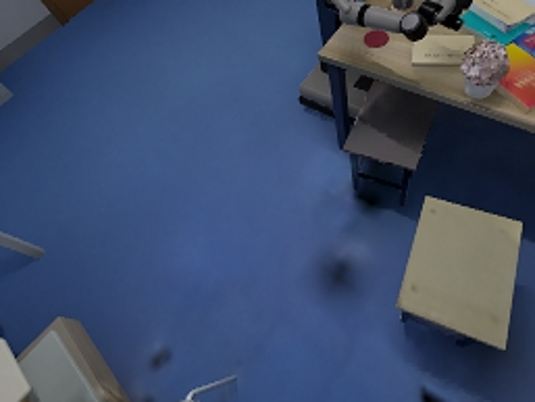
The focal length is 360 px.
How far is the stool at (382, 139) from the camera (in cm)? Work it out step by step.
Actual size ≈ 28.8 cm
Edges: (351, 129), (420, 153)
Size in the image = √((420 − 351)² + (153 − 129)²) = 73 px
Depth = focal length × actual size ÷ size in the image = 360 × 28.8 ÷ 73 = 142.0 cm
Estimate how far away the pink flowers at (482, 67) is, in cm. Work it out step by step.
Actual size ≈ 12.8 cm
Edges: (466, 51), (498, 83)
Size in the image = √((498 − 466)² + (83 − 51)²) = 45 px
Depth = focal length × actual size ÷ size in the image = 360 × 12.8 ÷ 45 = 102.4 cm
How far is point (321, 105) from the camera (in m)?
2.03
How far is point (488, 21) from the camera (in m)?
1.25
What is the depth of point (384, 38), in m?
1.33
